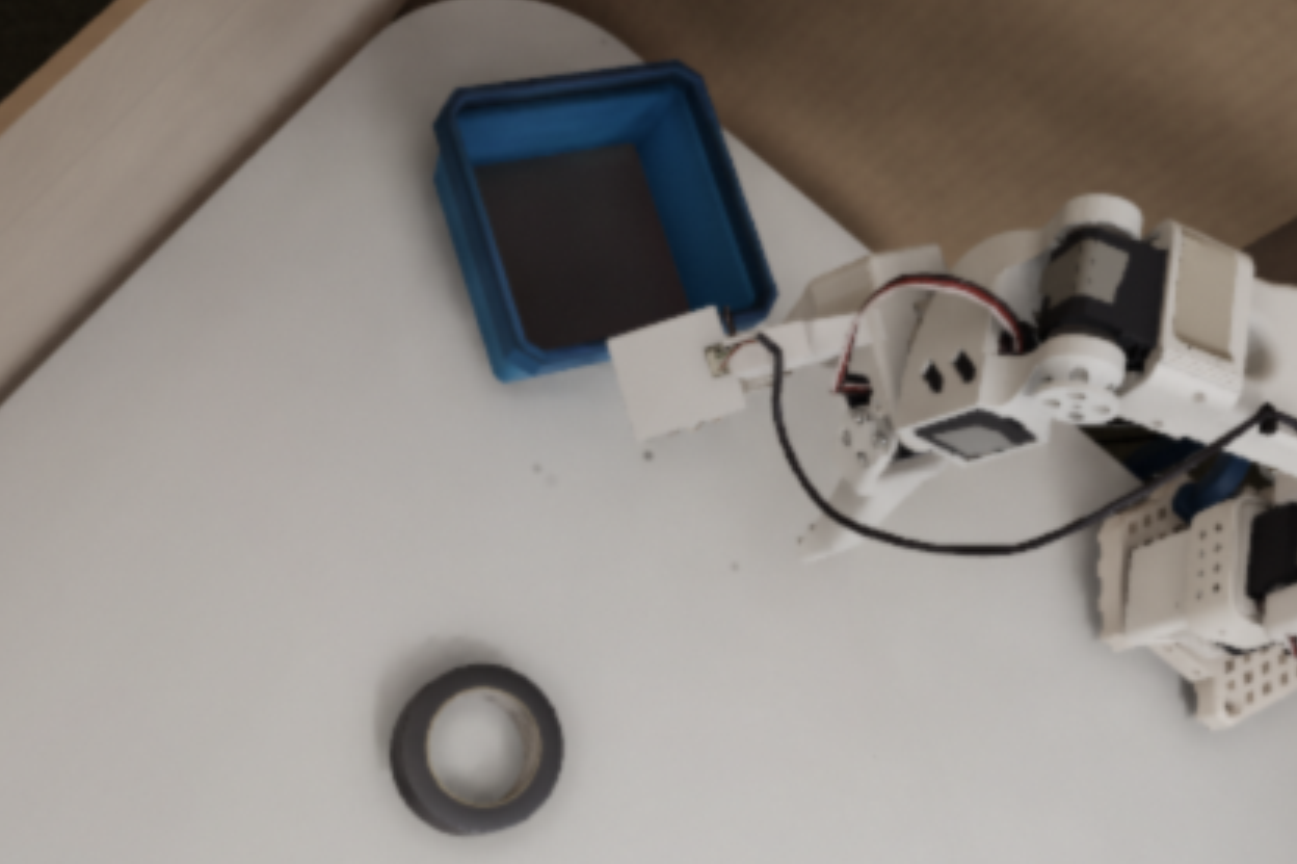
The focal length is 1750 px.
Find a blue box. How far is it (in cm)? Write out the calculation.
Position in the image: (581, 241)
Edge pixels: (452, 242), (738, 178)
Span in the image = √((738 − 452)² + (242 − 178)²) = 293 px
Actual span ≈ 11.5 cm
Depth = focal length × actual span / span in the image = 1750 × 11.5 / 293 = 68.7 cm
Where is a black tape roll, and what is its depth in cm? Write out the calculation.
Position in the image: (413, 740)
Edge pixels: (390, 750), (564, 750)
Span in the image = 564 − 390 = 174 px
Actual span ≈ 6.2 cm
Depth = focal length × actual span / span in the image = 1750 × 6.2 / 174 = 62.4 cm
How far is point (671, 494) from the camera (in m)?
0.700
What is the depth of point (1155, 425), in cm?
51.2
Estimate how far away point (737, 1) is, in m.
0.713
